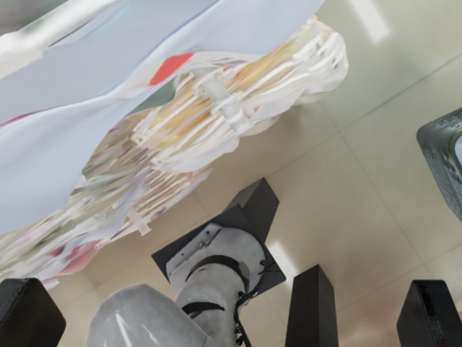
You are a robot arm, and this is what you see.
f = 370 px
[INFO] left/right shift for the spot at (1, 51): left: 2.9 inches
[INFO] range to the spot at (1, 51): 4.4 inches
